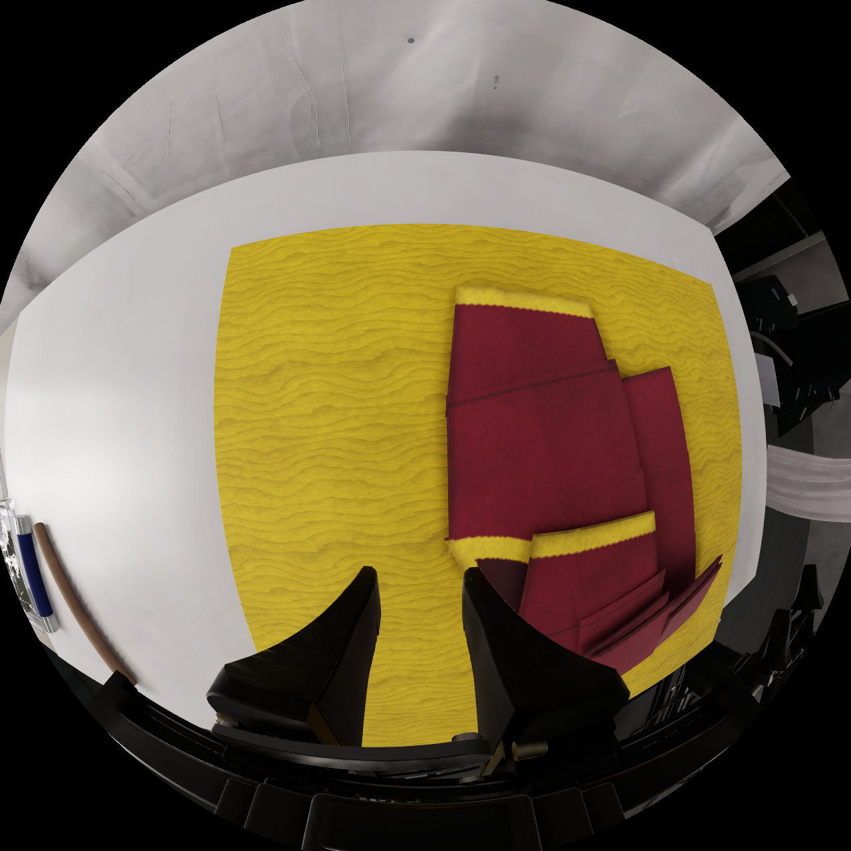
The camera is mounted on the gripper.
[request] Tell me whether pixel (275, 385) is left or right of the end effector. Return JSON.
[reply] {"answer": "left"}
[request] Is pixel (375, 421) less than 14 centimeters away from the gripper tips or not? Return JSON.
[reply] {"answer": true}
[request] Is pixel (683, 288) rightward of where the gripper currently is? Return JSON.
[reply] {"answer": true}
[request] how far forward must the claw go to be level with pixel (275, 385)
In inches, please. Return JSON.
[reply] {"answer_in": 2.9}
